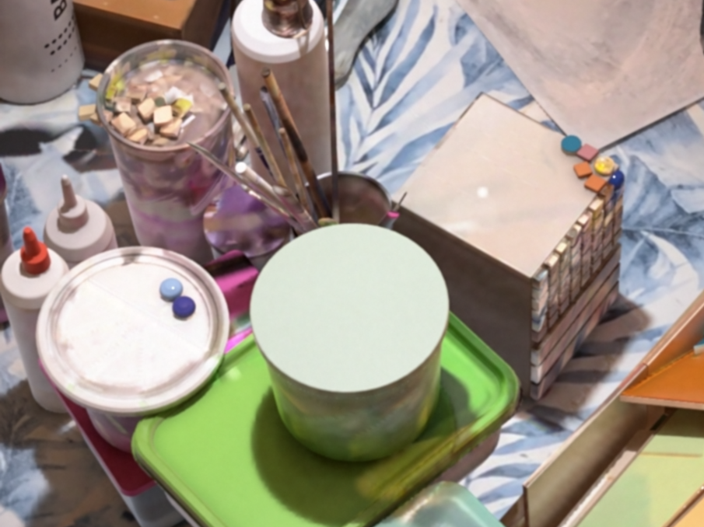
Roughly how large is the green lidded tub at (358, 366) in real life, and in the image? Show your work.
Actual size ≈ 13.5 cm
Edge pixels: (349, 224), (349, 460)
Apparent size = 460 - 224 = 236 px
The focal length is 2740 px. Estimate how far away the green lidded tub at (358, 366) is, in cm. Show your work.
Depth = focal length · actual size / apparent size = 2740 · 13.5 / 236 = 156.7 cm
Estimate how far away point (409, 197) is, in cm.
169.9
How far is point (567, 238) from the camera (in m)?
1.684
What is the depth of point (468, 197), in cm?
169.7
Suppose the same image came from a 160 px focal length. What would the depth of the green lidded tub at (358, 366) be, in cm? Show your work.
Depth = focal length · actual size / apparent size = 160 · 13.5 / 236 = 9.2 cm
